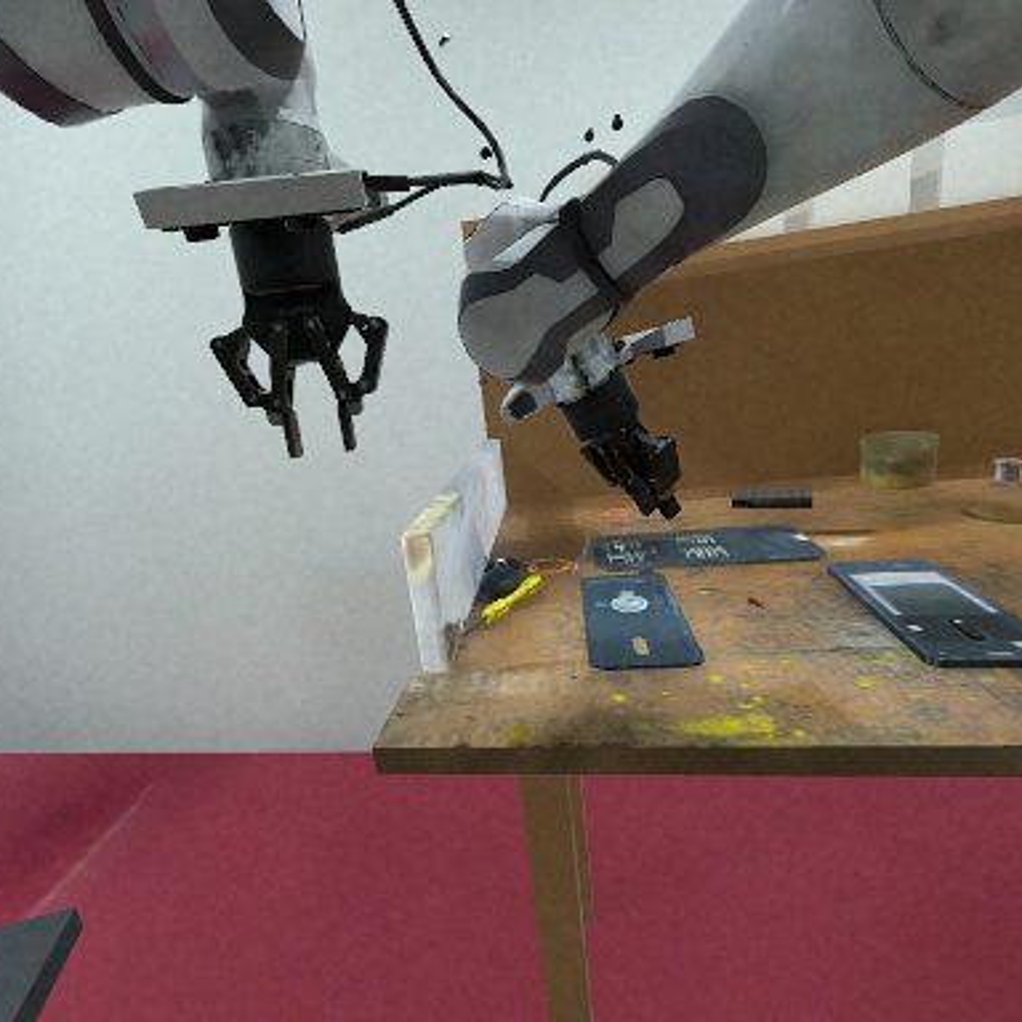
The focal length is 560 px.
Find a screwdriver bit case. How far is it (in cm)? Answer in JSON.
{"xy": [775, 538], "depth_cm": 58.8}
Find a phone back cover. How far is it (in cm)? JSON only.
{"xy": [672, 634], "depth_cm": 42.9}
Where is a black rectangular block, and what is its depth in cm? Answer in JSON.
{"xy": [783, 501], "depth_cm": 69.6}
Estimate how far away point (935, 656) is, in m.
0.350
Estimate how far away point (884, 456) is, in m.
0.710
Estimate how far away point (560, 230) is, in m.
0.330
